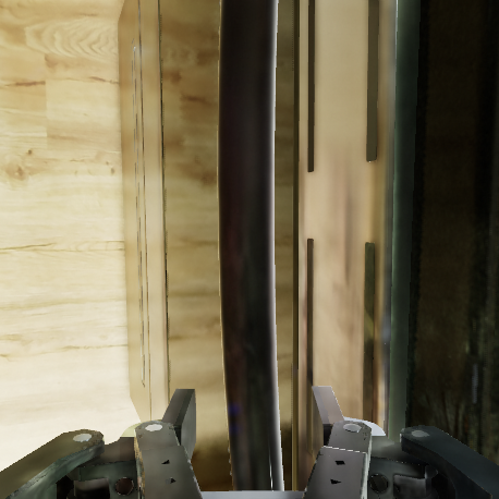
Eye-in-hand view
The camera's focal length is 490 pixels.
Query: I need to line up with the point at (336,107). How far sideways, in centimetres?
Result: 4.1 centimetres right
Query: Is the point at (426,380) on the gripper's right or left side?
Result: Right
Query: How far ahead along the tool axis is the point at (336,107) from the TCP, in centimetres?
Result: Approximately 7.1 centimetres
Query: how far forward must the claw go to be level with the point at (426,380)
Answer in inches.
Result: Approximately 0.4 inches
